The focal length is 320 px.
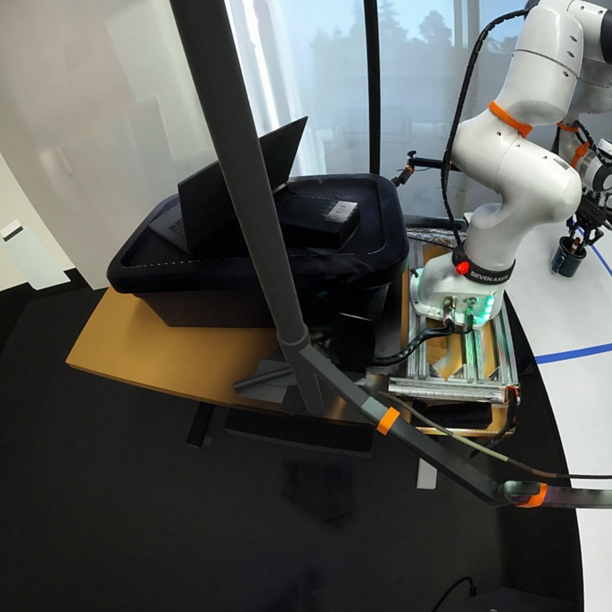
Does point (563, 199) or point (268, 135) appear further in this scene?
point (268, 135)

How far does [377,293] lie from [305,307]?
0.492 feet

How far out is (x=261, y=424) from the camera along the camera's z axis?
1.221m

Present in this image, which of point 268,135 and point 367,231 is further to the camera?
point 367,231

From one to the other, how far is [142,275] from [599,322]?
120.6cm

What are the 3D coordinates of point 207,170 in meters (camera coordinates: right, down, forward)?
(-0.157, -0.221, 0.476)

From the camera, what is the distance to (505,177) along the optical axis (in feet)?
1.324

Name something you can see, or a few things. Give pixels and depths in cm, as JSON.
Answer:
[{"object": "laptop", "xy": [215, 211], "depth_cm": 60.3}]

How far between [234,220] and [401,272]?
0.385 meters

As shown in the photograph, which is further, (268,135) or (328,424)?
(328,424)

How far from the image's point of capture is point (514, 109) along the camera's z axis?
1.143ft

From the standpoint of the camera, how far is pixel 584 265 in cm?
81.9

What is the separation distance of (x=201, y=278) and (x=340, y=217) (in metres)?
0.275

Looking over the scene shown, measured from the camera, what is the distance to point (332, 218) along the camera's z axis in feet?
1.863

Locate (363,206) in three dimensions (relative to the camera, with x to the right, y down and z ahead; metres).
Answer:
(0.129, -0.222, 0.692)

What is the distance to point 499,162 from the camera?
402mm

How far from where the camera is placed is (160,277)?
1.905 ft

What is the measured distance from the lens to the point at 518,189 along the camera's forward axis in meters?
0.394
